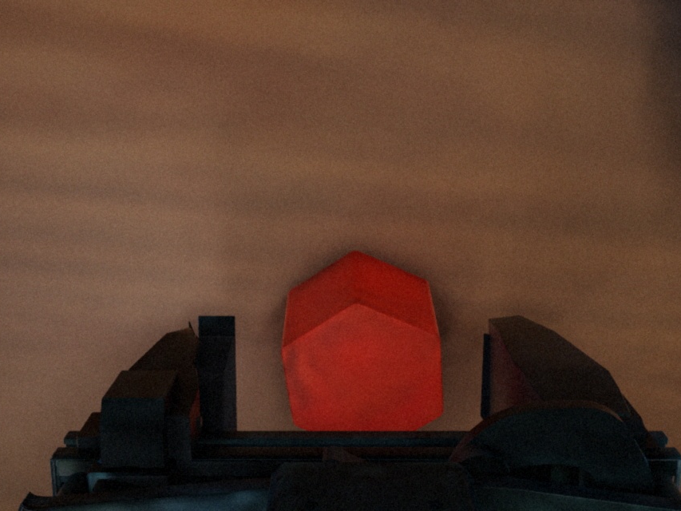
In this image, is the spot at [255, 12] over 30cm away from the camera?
No.
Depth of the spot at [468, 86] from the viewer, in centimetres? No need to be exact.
Roughly 19cm.
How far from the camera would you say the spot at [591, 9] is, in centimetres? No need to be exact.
About 18cm.
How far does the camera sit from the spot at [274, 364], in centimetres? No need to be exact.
About 21cm.
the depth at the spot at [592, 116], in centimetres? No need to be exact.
19cm from the camera.
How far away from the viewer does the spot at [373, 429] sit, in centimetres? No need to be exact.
Roughly 19cm from the viewpoint.
